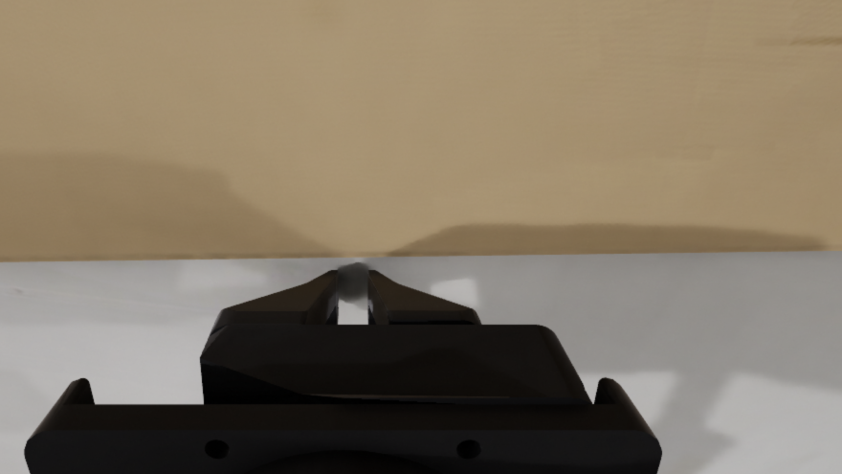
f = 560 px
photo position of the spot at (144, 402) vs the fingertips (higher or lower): lower
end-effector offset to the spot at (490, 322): 5.1 centimetres to the right / 1.8 centimetres down / 0.6 centimetres forward
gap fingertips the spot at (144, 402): 11.6 centimetres
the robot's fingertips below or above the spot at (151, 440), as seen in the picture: above
